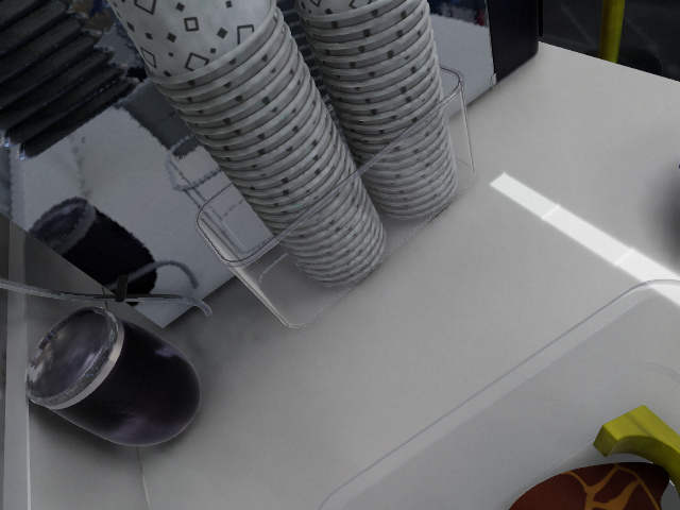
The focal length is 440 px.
| depth reading for the clear cup holder seen at column 405, row 193 | 373 mm |
| 3D dist the dark purple tumbler seen at column 105, row 380 to the clear cup holder seen at column 405, row 193 | 264 mm |
| the yellow toy arch seen at column 647, row 426 to the surface at column 516, row 73 dist | 398 mm |
| the surface at column 516, row 73 distance from lens | 497 mm |
